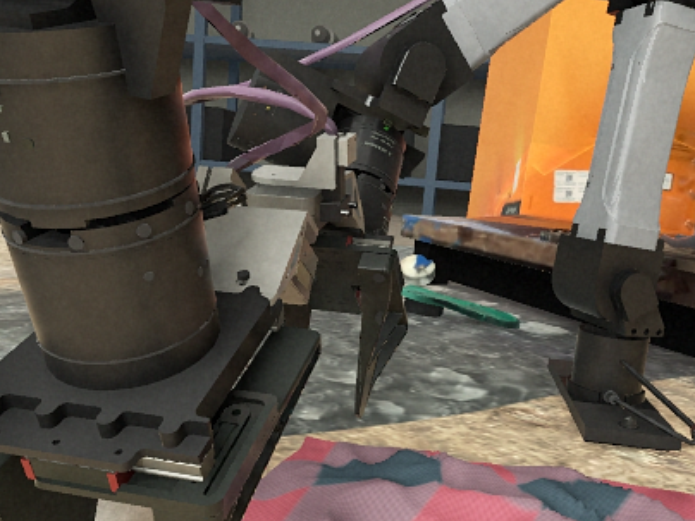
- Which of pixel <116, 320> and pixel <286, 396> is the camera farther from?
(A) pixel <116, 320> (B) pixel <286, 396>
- B
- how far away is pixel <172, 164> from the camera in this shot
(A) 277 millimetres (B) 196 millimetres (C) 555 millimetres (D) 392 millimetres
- B
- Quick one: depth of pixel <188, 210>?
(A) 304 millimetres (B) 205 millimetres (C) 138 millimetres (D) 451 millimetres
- B
